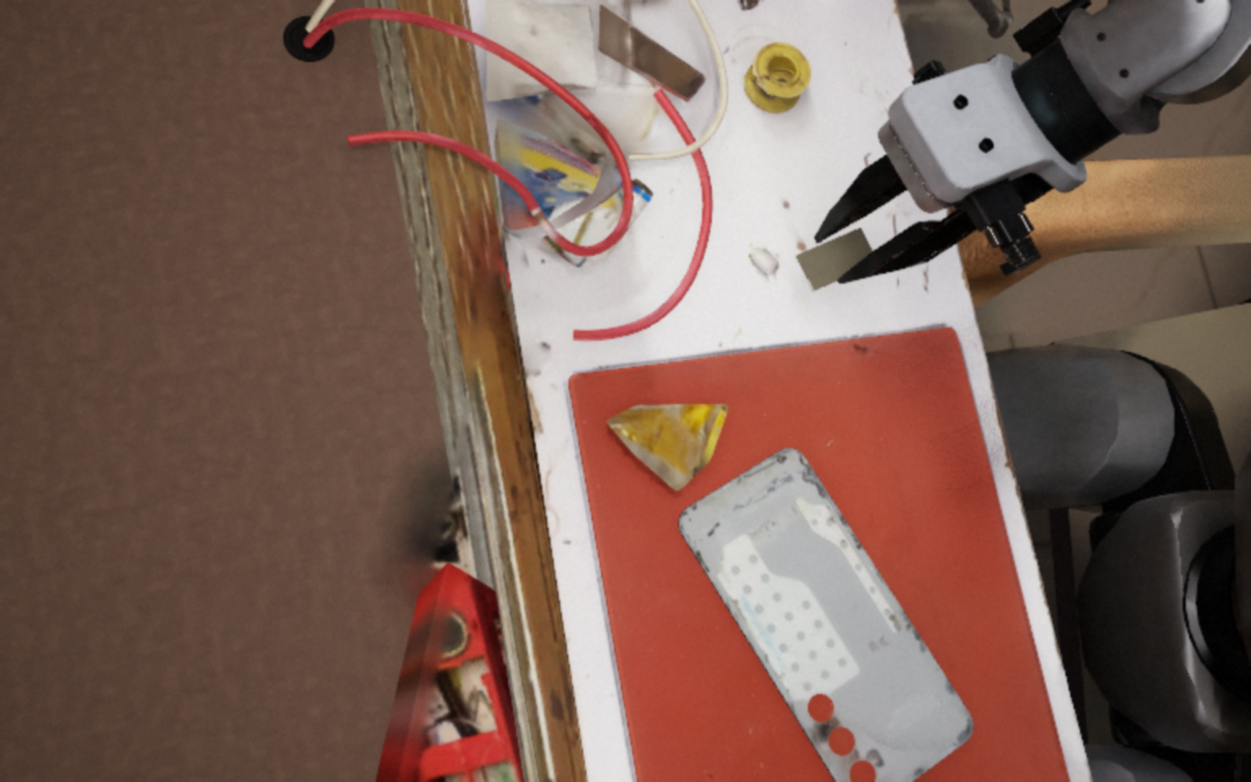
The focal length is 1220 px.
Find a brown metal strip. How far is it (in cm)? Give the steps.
Position in the image: (613, 41)
Edges: (599, 27), (695, 93)
Apparent size = sqrt((695 - 599)^2 + (93 - 27)^2) = 116 px
Physical size: about 6.0 cm
Distance from the camera = focal length * physical size / apparent size = 1220 * 6.0 / 116 = 63.1 cm
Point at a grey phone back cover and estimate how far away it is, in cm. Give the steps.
Position in the image: (784, 571)
Edges: (734, 479), (920, 776)
Apparent size = sqrt((920 - 734)^2 + (776 - 479)^2) = 350 px
Physical size: about 16.1 cm
Distance from the camera = focal length * physical size / apparent size = 1220 * 16.1 / 350 = 56.1 cm
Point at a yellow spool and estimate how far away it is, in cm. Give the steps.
Position in the image: (769, 93)
Edges: (757, 107), (796, 48)
Apparent size = sqrt((796 - 757)^2 + (107 - 48)^2) = 71 px
Physical size: about 3.5 cm
Distance from the camera = focal length * physical size / apparent size = 1220 * 3.5 / 71 = 60.1 cm
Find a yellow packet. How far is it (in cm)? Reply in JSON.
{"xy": [668, 453], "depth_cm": 57.2}
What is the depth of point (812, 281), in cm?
58.4
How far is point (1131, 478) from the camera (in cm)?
68.5
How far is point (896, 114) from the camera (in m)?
0.476
